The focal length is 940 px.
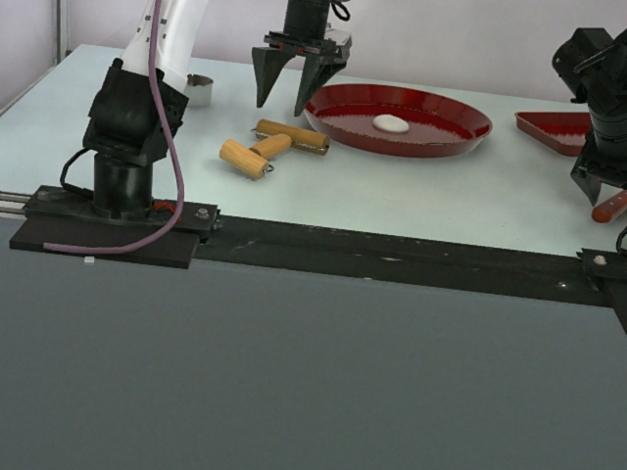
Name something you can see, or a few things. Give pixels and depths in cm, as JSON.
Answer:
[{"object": "red round tray", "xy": [442, 131], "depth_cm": 147.9}, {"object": "wooden double ended dough roller", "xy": [309, 140], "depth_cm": 130.6}, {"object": "white dough", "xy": [394, 124], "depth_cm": 144.7}]

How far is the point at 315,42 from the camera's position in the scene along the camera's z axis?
48.35 inches

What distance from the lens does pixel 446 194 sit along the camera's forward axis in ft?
4.049

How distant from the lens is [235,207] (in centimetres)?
111.5

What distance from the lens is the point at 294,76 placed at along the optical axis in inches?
66.88

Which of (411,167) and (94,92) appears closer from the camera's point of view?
(411,167)

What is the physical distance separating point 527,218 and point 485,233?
3.53 inches

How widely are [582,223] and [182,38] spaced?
1.828ft

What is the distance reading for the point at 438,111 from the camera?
156.3 cm

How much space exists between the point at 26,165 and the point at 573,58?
2.216ft

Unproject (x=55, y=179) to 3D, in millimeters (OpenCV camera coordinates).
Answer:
(-312, -67, 1130)

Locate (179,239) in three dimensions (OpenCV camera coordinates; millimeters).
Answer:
(-140, 5, 976)

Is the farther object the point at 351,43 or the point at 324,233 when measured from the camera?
the point at 351,43

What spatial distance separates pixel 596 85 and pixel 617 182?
5.20 inches

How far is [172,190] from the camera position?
1.141 m

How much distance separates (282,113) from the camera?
148.6 centimetres

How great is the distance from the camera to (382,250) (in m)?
1.032

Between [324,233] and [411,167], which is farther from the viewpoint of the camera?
[411,167]
